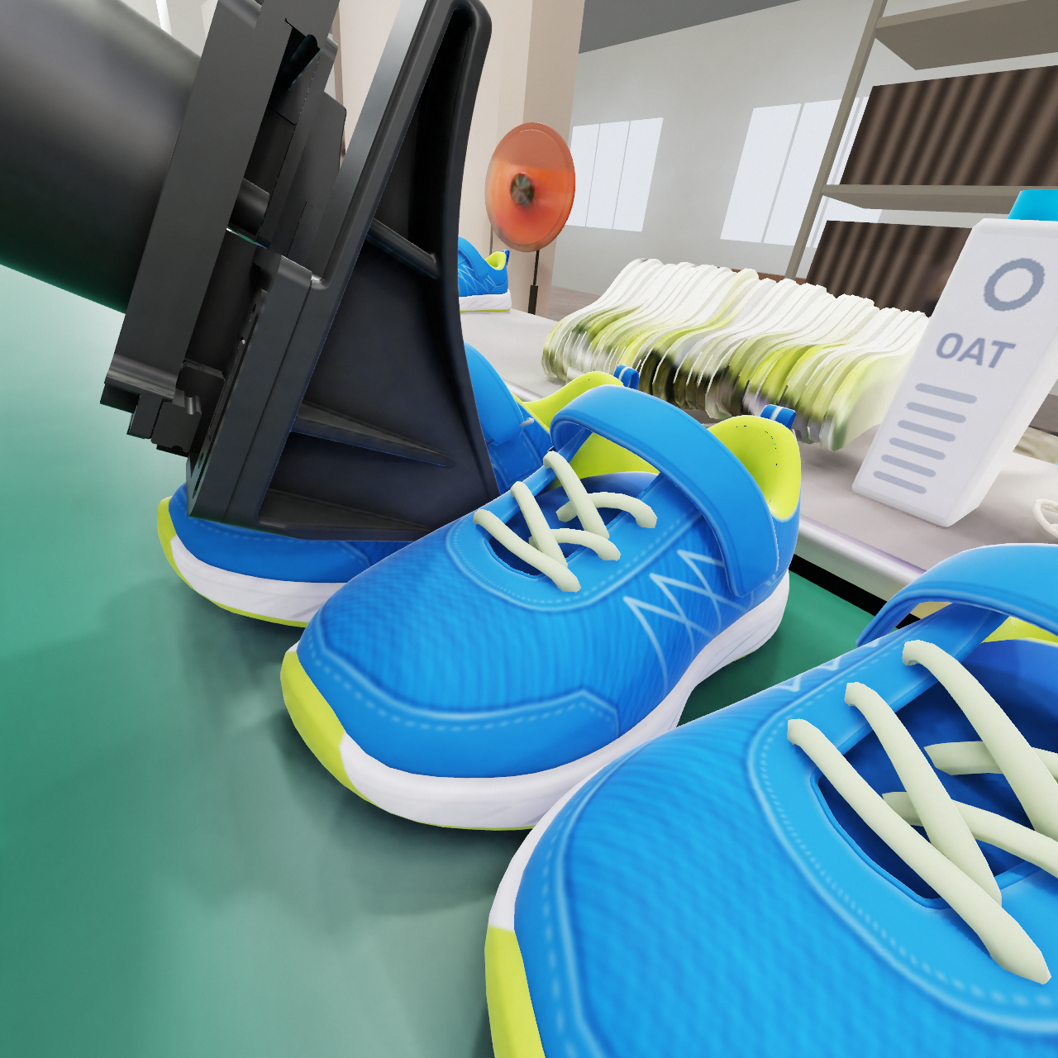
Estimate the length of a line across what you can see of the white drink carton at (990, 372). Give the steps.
Physical span ~ 5.4 cm
Edge pixels: (920, 339), (1045, 398)
Span in pixels = sqrt((1045 - 920)**2 + (398 - 339)**2) = 138 px
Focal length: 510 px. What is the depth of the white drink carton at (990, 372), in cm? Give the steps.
Distance from the camera = focal length * physical span / span in pixels = 510 * 5.4 / 138 = 20.0 cm
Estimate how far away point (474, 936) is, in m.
0.093
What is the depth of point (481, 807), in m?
0.096
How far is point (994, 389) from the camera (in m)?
0.192
